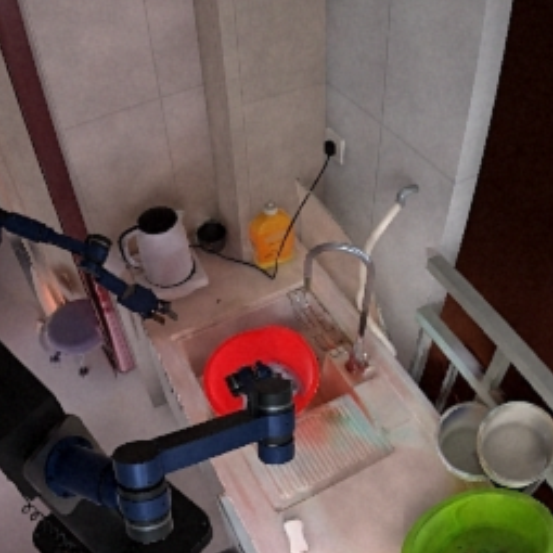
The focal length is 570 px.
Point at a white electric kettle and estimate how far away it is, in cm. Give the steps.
Pixel: (159, 246)
Opposite edges: (147, 209), (160, 285)
Apparent span = sqrt((160 - 147)^2 + (285 - 209)^2) = 77 px
Physical span: about 25.0 cm
Distance from the camera = focal length * physical span / apparent span = 570 * 25.0 / 77 = 185.1 cm
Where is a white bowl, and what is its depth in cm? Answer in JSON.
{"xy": [534, 441], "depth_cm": 124.1}
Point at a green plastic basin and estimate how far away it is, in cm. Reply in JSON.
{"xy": [491, 541], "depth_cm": 120.4}
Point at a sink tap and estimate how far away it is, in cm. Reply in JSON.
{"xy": [361, 254], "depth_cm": 131.8}
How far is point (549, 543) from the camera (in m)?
1.039
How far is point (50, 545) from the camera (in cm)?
186.7
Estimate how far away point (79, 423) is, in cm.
109.3
